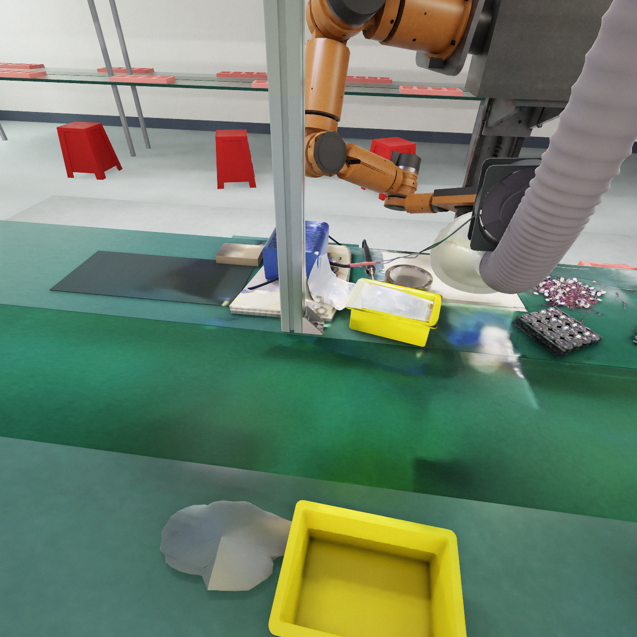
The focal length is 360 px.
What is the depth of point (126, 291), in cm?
76.8
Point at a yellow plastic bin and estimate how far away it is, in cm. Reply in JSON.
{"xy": [362, 316], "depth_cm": 66.4}
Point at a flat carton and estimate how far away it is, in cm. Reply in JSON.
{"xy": [248, 254], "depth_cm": 86.6}
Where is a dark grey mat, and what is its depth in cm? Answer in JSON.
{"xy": [126, 281], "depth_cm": 79.6}
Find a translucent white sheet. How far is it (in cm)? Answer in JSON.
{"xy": [318, 283], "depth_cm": 73.8}
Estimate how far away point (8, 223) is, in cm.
101.9
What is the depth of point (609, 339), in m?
0.685
